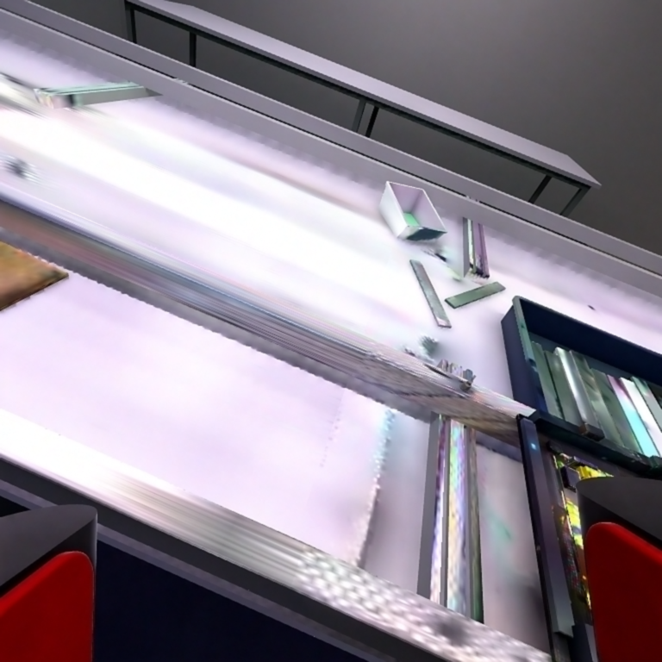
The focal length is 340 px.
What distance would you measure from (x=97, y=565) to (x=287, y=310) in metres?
0.867

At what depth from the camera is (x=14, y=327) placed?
0.345 meters

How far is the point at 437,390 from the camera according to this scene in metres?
0.368

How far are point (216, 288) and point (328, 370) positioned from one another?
0.162 meters

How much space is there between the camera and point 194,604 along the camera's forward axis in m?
0.799

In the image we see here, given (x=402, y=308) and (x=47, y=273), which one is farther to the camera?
(x=402, y=308)

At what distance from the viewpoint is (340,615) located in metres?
0.206

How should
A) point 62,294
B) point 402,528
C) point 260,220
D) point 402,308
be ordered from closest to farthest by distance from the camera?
point 402,528 → point 62,294 → point 402,308 → point 260,220

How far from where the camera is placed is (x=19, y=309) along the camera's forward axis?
36.0 centimetres

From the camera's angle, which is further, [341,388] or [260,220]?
[260,220]

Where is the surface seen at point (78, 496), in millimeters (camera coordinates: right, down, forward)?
(-154, 101, 209)

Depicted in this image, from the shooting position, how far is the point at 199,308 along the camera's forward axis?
0.395 m

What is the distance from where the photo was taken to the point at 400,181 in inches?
35.12

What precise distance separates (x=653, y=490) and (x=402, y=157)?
113.1 cm

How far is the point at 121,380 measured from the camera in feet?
1.103

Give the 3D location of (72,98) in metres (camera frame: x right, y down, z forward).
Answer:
(-0.573, -0.515, 0.758)

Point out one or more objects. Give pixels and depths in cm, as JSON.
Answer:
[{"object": "rail", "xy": [432, 396], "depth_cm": 37.5}, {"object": "pale cyan bar", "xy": [631, 415], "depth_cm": 50.6}, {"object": "open bin", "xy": [405, 202], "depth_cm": 84.3}]
